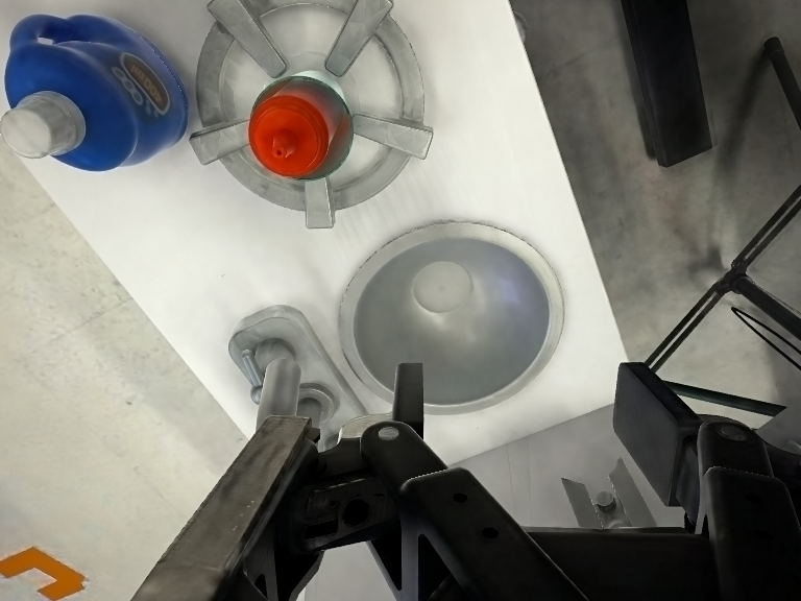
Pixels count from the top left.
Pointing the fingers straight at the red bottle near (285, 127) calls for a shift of 84 millimeters to the left and 72 millimeters up.
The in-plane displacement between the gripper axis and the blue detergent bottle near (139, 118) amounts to 159 millimeters to the left and 76 millimeters up.
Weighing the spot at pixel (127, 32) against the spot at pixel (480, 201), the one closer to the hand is the spot at pixel (480, 201).
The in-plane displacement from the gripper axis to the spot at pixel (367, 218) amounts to 60 millimeters to the left and 13 millimeters up.
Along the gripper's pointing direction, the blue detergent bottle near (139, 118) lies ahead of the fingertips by 125 millimeters.
